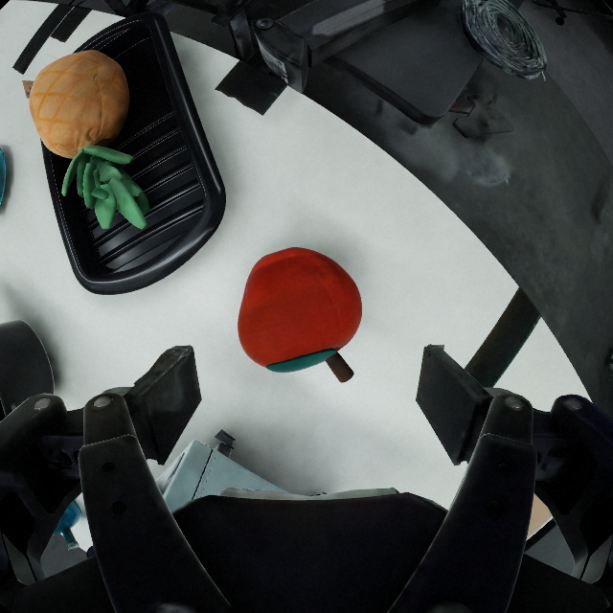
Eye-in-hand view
What's the range from the camera to the red toy fruit at x=300, y=315? [centimetres] Answer in a sentence.
The depth at the red toy fruit at x=300, y=315 is 15.5 cm.
The spot at x=76, y=203 is further than the spot at x=259, y=36 by how much? [centimetres] Answer in a sentence.
The spot at x=76, y=203 sits deeper in the scene than the spot at x=259, y=36, by 5.5 cm.
Give me the range from the camera to the orange toy at x=86, y=82. [centimetres] Answer in a sentence.
Looking through the camera, the orange toy at x=86, y=82 is about 12.1 cm away.
Estimate depth: the spot at x=535, y=510. [centimetres] Answer in a sentence.
The spot at x=535, y=510 lies at roughly 31.7 cm from the camera.
the depth at the spot at x=229, y=179? [centimetres] Answer in a sentence.
The camera is separated from the spot at x=229, y=179 by 20.7 cm.
